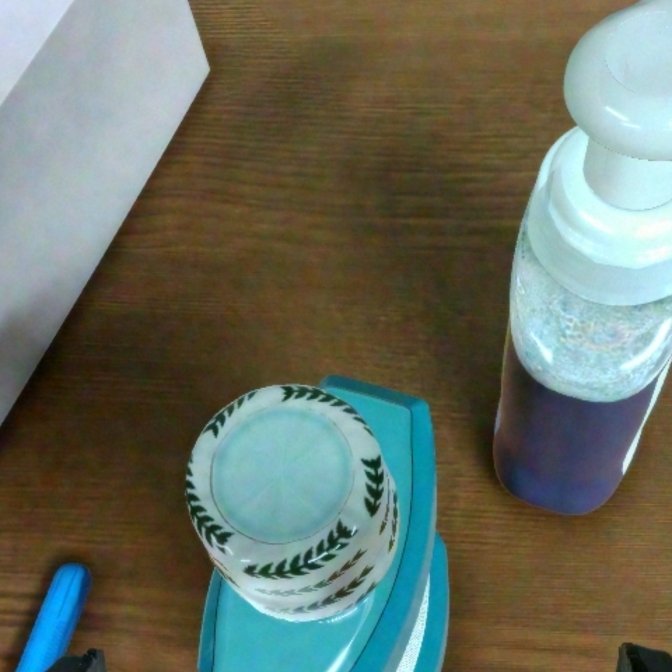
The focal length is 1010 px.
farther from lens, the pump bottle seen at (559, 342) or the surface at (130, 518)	The surface at (130, 518).
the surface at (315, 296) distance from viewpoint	36.9 cm.
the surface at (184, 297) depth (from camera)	37.5 cm.
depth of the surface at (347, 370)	35.4 cm.
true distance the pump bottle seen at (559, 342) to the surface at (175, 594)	15.7 cm.
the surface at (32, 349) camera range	36.1 cm.
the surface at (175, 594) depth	32.6 cm.
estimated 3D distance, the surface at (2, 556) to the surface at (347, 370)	13.0 cm.
